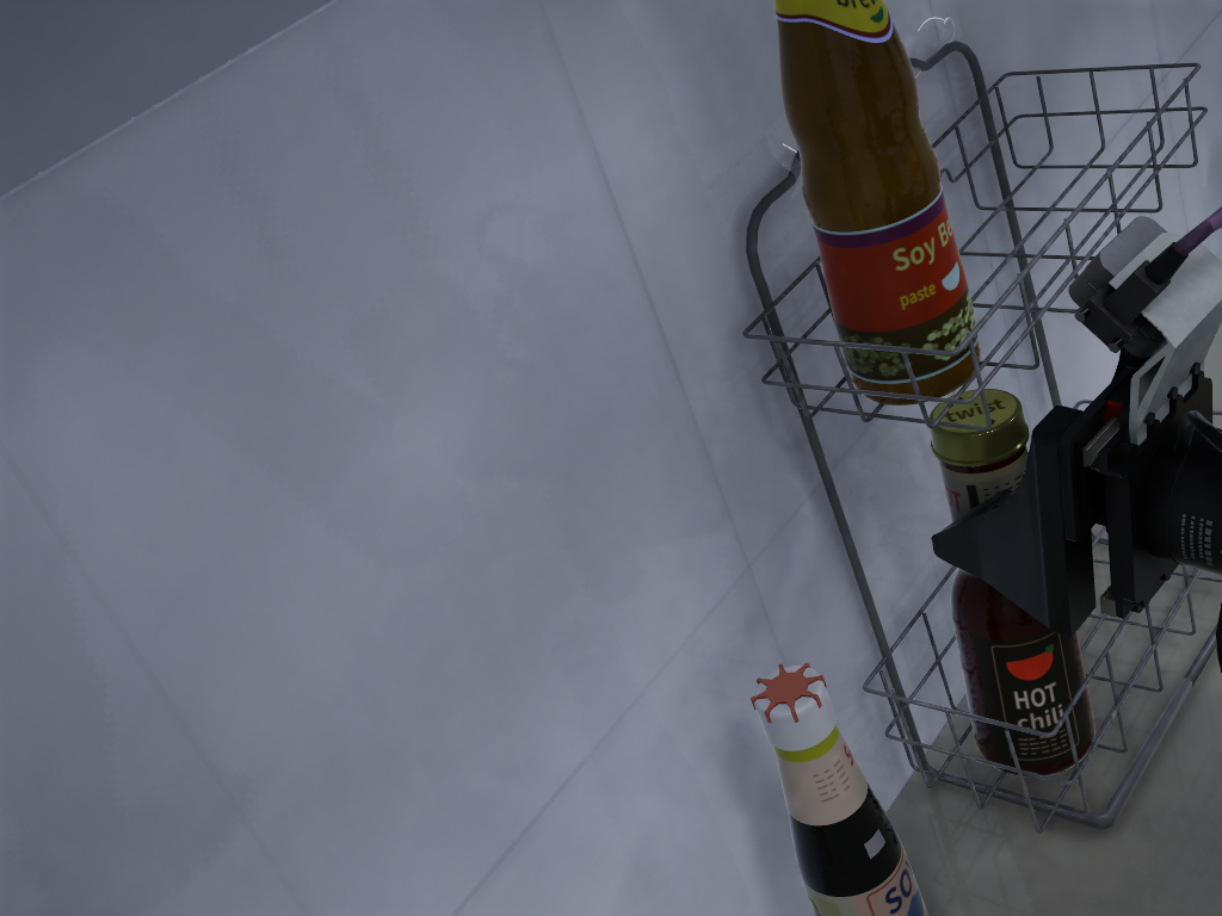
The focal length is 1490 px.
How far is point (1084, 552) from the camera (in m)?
0.61
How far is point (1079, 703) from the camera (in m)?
0.72
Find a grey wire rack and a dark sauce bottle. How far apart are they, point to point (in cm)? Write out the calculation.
Grey wire rack: at (903, 704), depth ≈ 76.3 cm
Dark sauce bottle: at (828, 850), depth ≈ 61.8 cm
Gap in the image plane ≈ 7.0 cm
Depth gap = 76.3 − 61.8 = 14.5 cm
Distance = √(gap in the image plane² + depth gap²) = √(7.0² + 14.5²) = 16.1 cm
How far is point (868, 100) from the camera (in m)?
0.56
